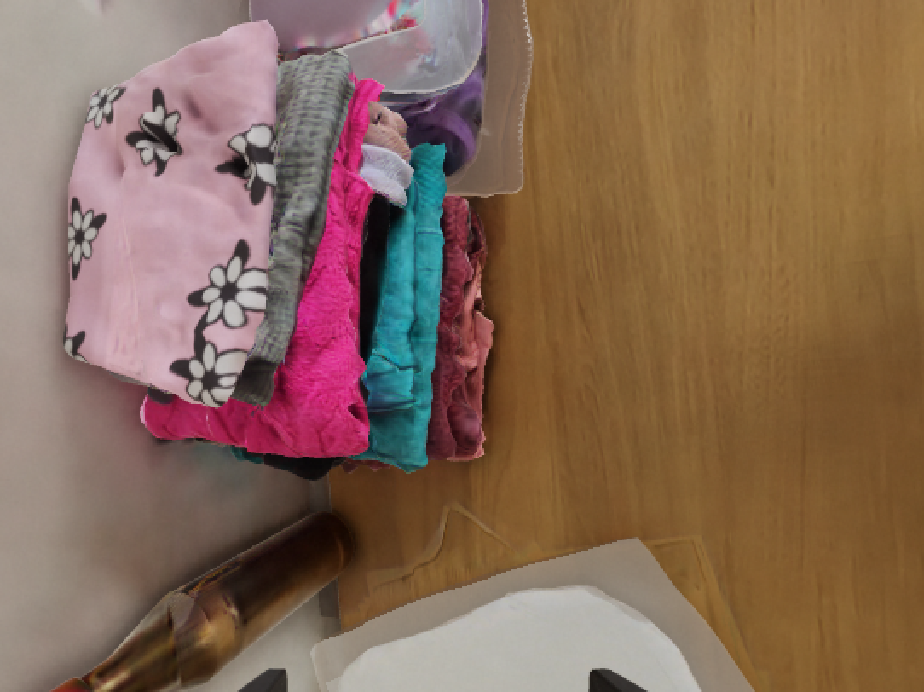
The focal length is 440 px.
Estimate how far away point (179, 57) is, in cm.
21.3
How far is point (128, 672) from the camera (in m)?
0.23
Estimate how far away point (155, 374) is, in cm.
18.5
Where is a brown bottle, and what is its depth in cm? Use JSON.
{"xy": [167, 650], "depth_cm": 24.3}
